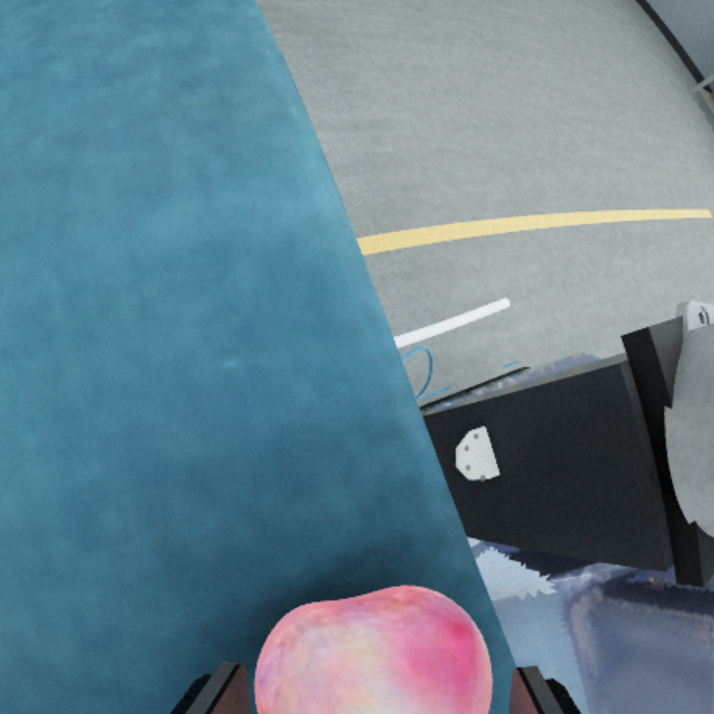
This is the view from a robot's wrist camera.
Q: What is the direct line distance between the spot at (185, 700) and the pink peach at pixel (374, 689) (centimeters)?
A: about 5.6 centimeters
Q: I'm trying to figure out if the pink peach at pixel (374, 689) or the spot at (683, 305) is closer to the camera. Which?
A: the pink peach at pixel (374, 689)
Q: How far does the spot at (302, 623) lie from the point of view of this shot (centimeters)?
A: about 11.1 centimeters
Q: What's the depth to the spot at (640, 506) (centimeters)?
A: about 23.4 centimeters
